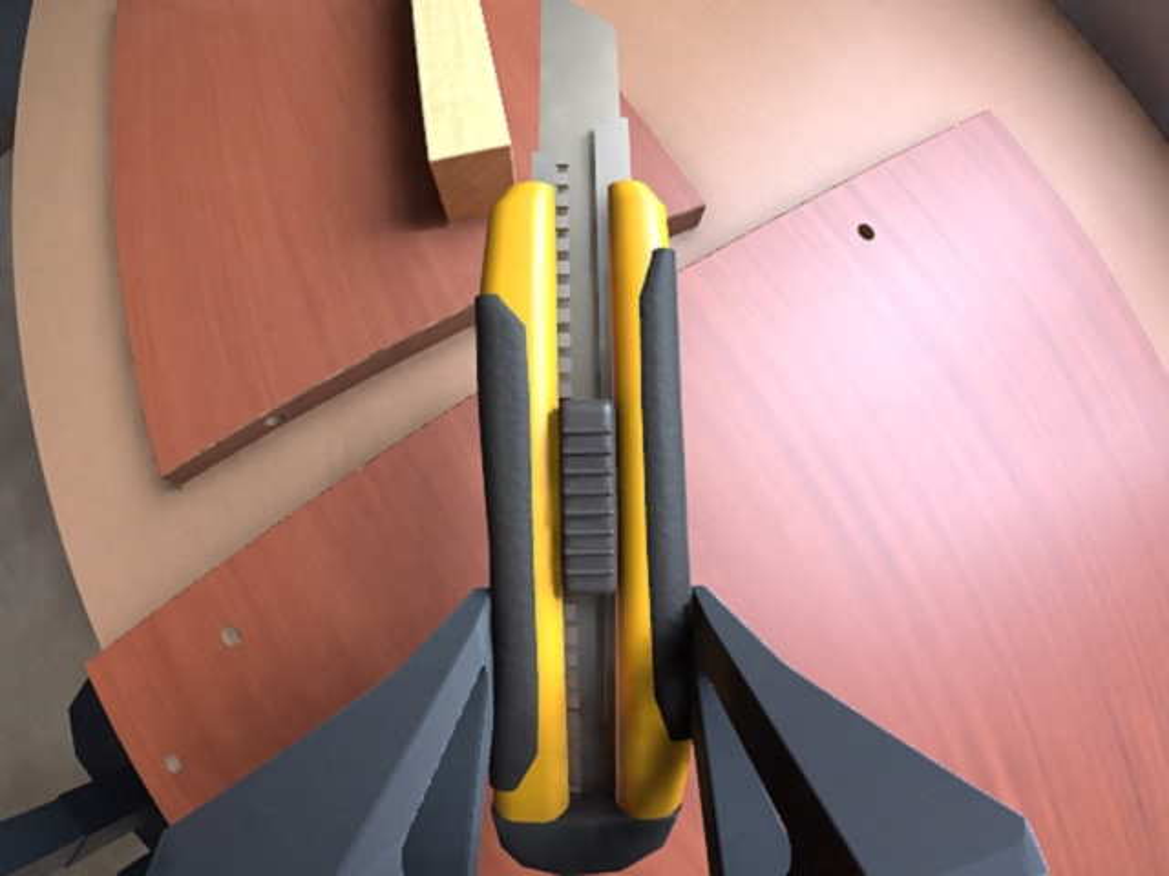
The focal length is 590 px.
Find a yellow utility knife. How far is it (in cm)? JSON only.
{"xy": [554, 517], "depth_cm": 10.2}
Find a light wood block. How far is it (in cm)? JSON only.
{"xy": [452, 42], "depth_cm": 17.8}
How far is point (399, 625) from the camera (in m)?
0.177
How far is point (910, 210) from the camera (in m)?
0.216
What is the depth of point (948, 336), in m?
0.204
